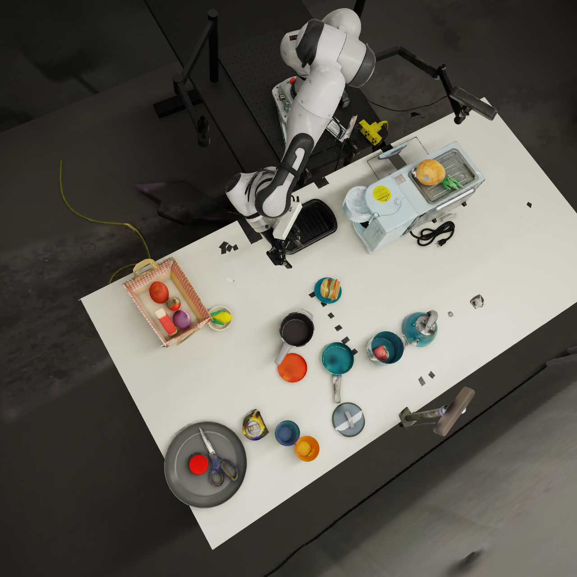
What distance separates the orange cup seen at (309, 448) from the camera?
1.65 meters
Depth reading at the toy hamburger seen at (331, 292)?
1.75 meters
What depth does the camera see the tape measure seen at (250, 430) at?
1.60 meters
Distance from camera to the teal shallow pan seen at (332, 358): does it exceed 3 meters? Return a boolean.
false
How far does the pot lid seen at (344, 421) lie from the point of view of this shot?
1.68 meters
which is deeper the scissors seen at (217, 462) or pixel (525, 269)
pixel (525, 269)
